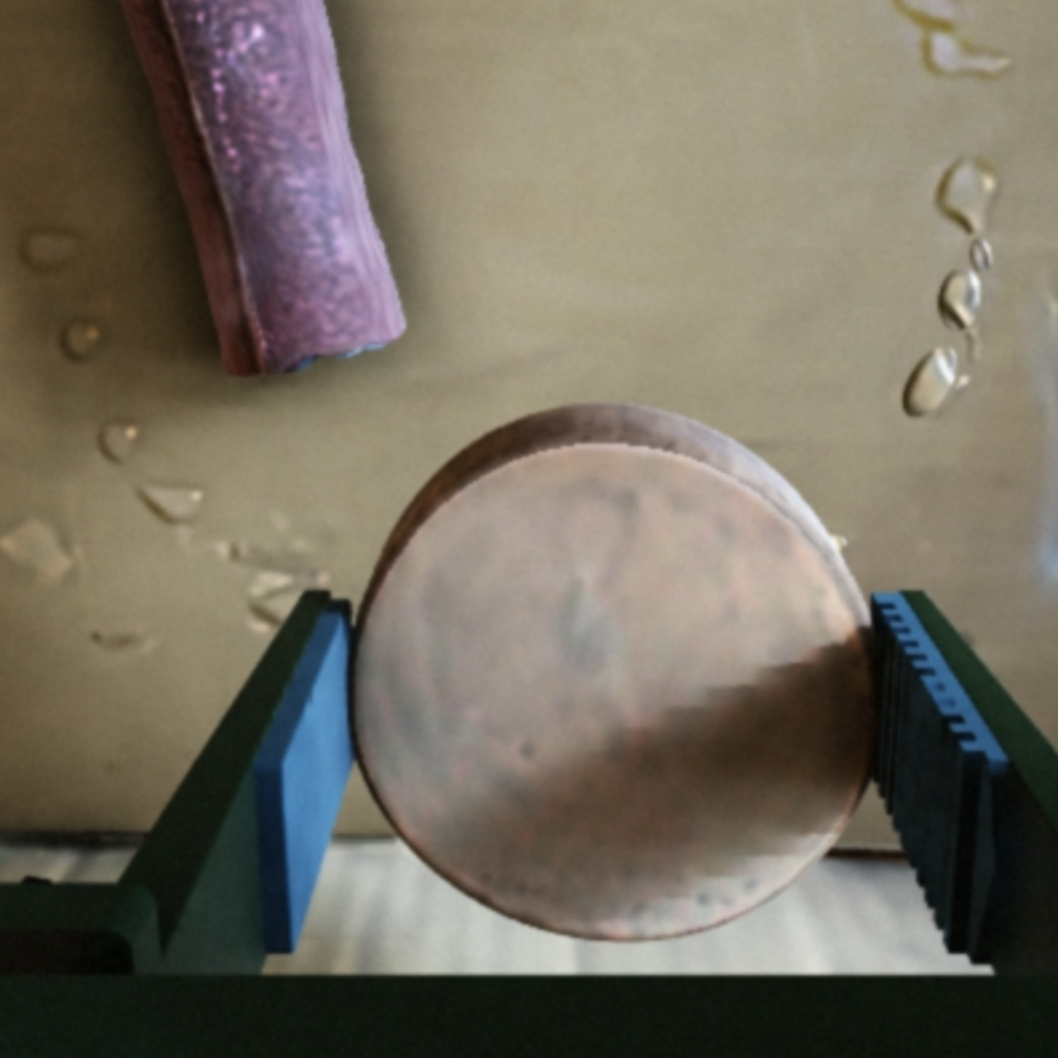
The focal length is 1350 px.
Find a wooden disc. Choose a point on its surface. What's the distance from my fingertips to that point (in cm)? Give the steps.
Where the fingertips would meet: at (613, 674), depth ≈ 18.5 cm
Wooden disc: at (570, 695), depth ≈ 17.7 cm
Forward = object depth - fingertip depth = 17.7 - 18.5 = -0.8 cm
Right of the fingertips ≈ -0.6 cm
Down from the fingertips ≈ 0.1 cm
Straight-line distance = sqrt(forward^2 + right^2 + down^2) = sqrt((-0.8)^2 + (-0.6)^2 + 0.1^2) = 1.0 cm
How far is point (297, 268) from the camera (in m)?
0.222
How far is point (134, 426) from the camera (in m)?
0.253
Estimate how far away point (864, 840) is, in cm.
27.1
